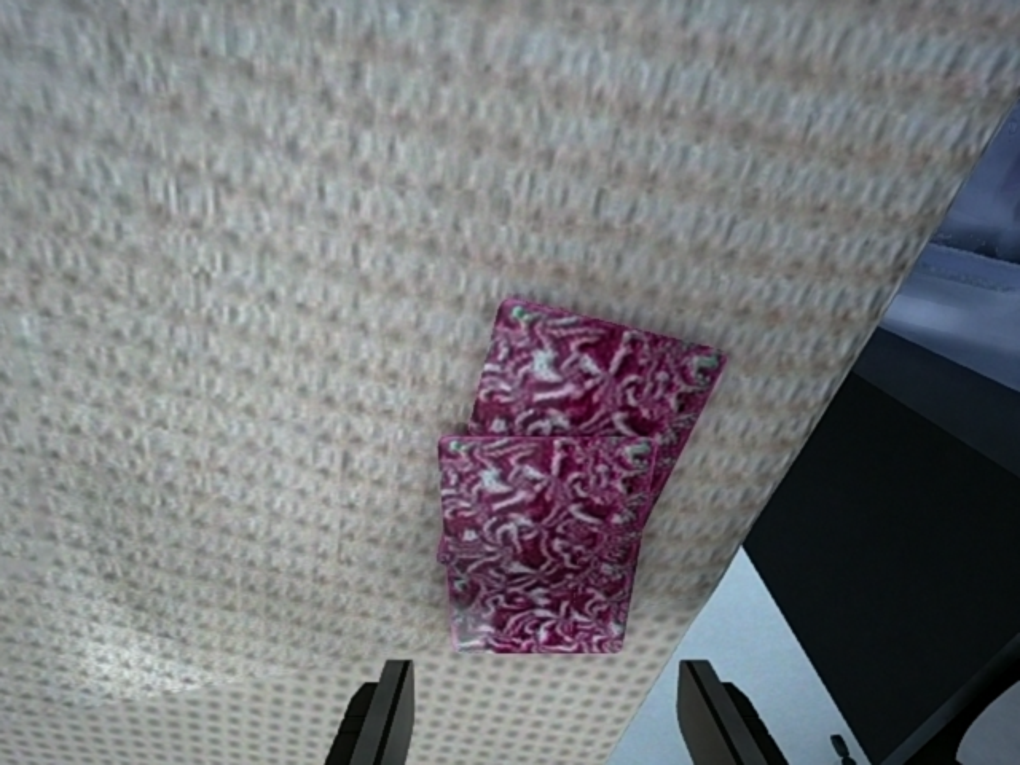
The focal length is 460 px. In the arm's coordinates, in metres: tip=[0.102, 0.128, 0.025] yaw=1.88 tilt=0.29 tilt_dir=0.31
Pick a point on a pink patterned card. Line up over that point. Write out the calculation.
Pink patterned card: pixel (563, 569)
Spot straight below the gripper: (541, 621)
Gap right in the picture ≈ 0.006 m
Gap up in the picture ≈ 0.023 m
Picture right, in the arm's axes = (cos(yaw), sin(yaw)) = (cos(1.88), sin(1.88)) = (-0.304, 0.953)
Picture up, in the arm's axes = (-sin(yaw), cos(yaw)) = (-0.953, -0.304)
Move = gap right × picture right + gap up × picture up = 0.006 × (-0.304, 0.953) + 0.023 × (-0.953, -0.304) = (-0.024, -0.001) m
Goal = tip + move = (0.102, 0.128) + (-0.024, -0.001) = (0.078, 0.127) m
Length of the move = √((-0.024)² + (-0.001)²) = 0.024 m
Lined up to begin with (within 0.02 m)? 0.024 ≥ 0.02, so no
